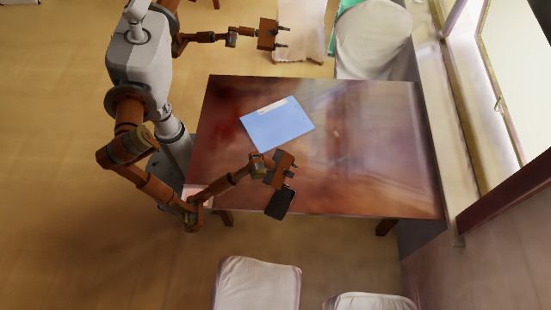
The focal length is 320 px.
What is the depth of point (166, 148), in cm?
164.6
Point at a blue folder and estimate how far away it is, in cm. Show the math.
Location: (266, 125)
Edges: (249, 136), (303, 110)
Span in the image = √((303 − 249)² + (136 − 110)²) = 60 px
True span ≈ 31.3 cm
Distance from the camera = focal length × true span / span in the image = 320 × 31.3 / 60 = 166.9 cm
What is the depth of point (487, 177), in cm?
141.4
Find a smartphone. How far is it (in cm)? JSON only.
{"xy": [281, 198], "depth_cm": 143.9}
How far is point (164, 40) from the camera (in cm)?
116.8
